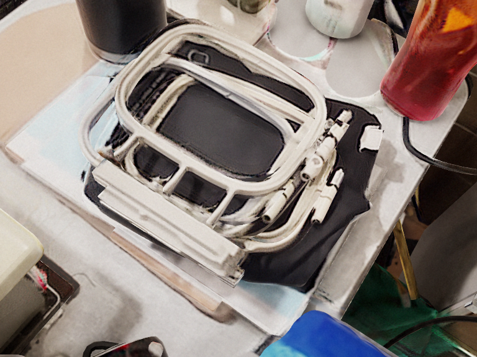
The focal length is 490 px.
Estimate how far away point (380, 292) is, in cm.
68.2
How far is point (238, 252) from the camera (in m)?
0.356
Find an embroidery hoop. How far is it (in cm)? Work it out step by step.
Position in the image: (122, 202)
Edges: (101, 191), (240, 279)
Apparent size = √((240 − 101)² + (279 − 191)²) = 165 px
Actual size ≈ 12.2 cm
Depth = focal length × actual size / apparent size = 490 × 12.2 / 165 = 36.2 cm
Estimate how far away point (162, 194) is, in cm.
39.5
